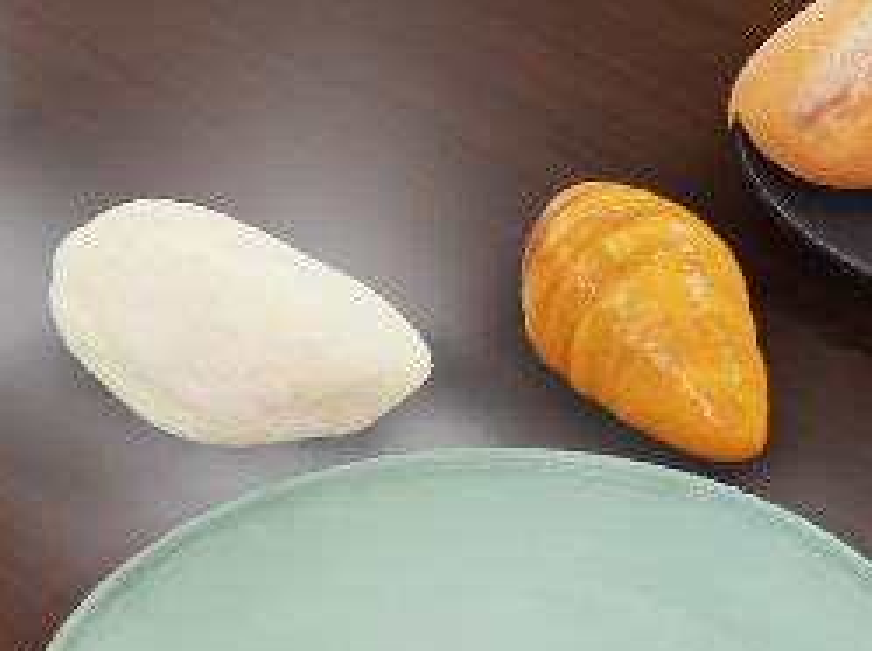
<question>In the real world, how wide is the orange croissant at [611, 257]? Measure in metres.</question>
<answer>Something like 0.069 meters.</answer>
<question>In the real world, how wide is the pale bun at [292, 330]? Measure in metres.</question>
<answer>Something like 0.068 meters.</answer>
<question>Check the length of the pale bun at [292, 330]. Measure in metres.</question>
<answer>Somewhere around 0.118 meters.</answer>
